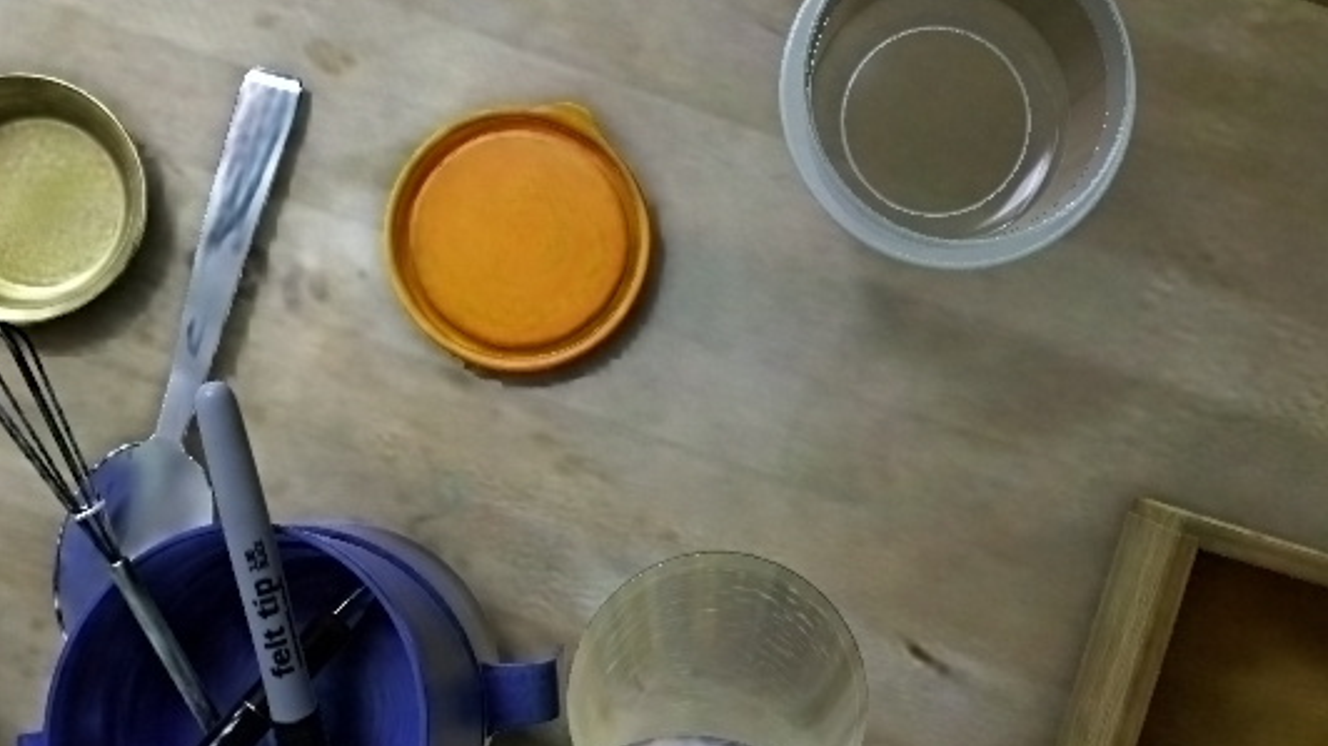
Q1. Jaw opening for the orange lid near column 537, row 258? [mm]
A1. About 79 mm

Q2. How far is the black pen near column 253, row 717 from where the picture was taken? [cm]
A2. About 39.0 cm

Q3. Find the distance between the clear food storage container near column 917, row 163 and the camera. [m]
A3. About 0.451 m

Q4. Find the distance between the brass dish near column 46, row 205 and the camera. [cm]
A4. About 44.8 cm

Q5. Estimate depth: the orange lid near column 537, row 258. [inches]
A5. About 17.7 in

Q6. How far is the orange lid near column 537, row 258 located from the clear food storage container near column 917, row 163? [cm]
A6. About 11.9 cm

